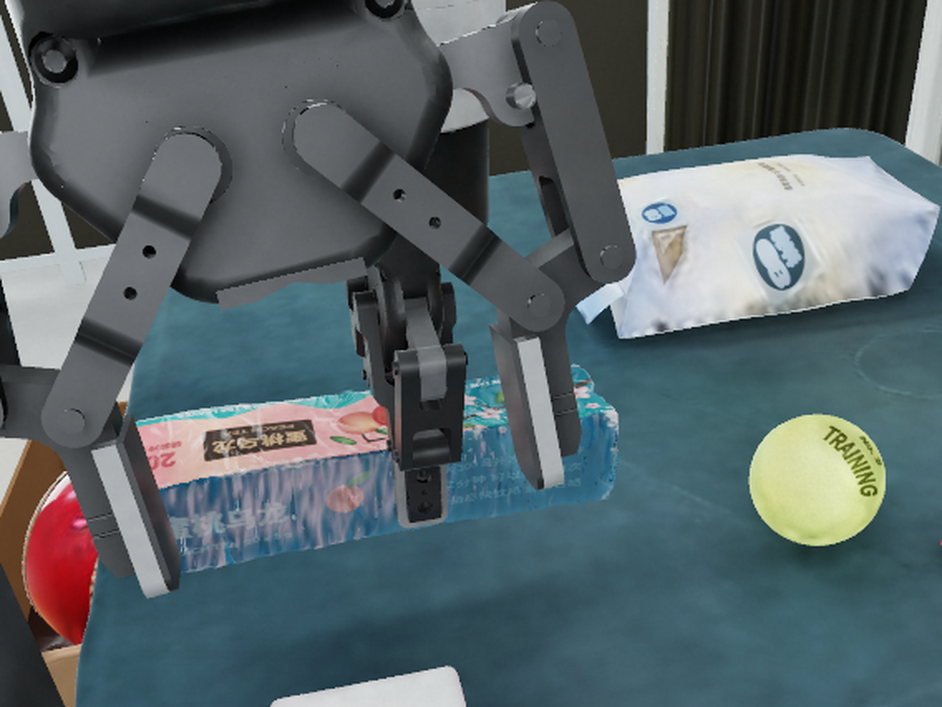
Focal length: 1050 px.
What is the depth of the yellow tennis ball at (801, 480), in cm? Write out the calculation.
Real size ≈ 6.5 cm
Endpoints: (749, 480), (885, 480)
Size in pixels = 885 - 749 = 136 px
Depth = focal length * real size / size in pixels = 1050 * 6.5 / 136 = 50.2 cm
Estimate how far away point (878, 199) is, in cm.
72.0
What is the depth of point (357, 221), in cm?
21.7
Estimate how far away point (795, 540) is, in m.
0.53
